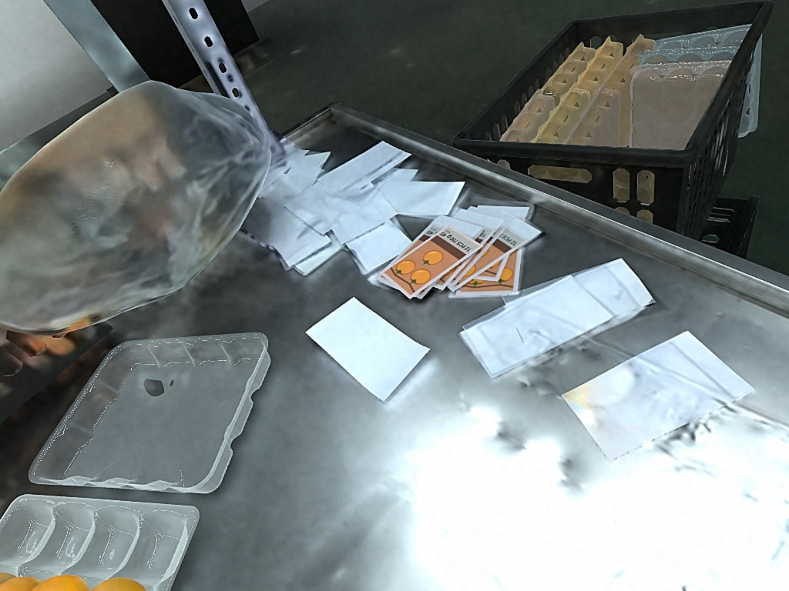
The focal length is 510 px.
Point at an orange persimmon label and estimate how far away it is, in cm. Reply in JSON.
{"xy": [425, 265], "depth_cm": 54.2}
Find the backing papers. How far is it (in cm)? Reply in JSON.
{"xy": [539, 322], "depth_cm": 45.6}
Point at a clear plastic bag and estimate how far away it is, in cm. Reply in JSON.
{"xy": [99, 215], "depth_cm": 45.6}
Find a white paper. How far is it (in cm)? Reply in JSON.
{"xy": [611, 282], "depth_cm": 46.2}
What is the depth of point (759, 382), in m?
0.364
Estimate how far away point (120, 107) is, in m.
0.459
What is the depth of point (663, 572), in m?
0.304
